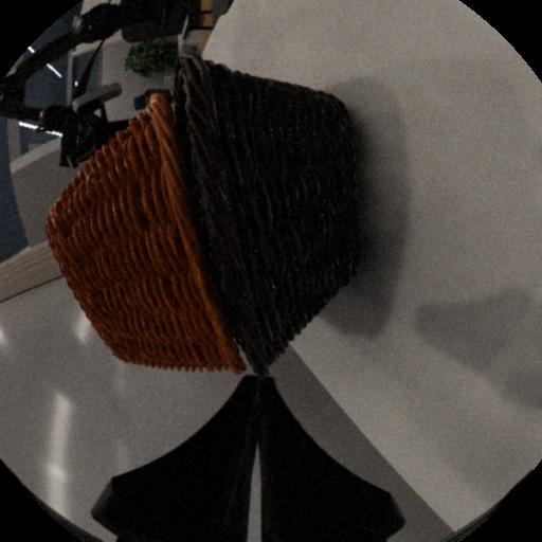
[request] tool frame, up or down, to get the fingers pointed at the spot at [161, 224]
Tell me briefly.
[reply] It's up in the gripper's frame.
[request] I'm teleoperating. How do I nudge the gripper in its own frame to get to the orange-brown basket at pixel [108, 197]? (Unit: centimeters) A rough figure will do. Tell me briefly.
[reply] Move 7 centimetres left, 8 centimetres up and 1 centimetre forward.
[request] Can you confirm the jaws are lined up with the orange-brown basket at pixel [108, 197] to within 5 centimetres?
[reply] No.
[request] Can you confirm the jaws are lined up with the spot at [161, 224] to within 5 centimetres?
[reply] No.
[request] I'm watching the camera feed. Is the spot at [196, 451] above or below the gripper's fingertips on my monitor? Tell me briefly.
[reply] The spot at [196, 451] appears below the gripper's fingertips in the photo.
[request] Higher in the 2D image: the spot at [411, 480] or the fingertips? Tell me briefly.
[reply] In the 2D image, the fingertips appear higher than the spot at [411, 480].
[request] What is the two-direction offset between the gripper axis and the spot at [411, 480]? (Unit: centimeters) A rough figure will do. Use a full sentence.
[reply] Before approaching the spot at [411, 480], the arm must first move 15 centimetres right and 17 centimetres down.
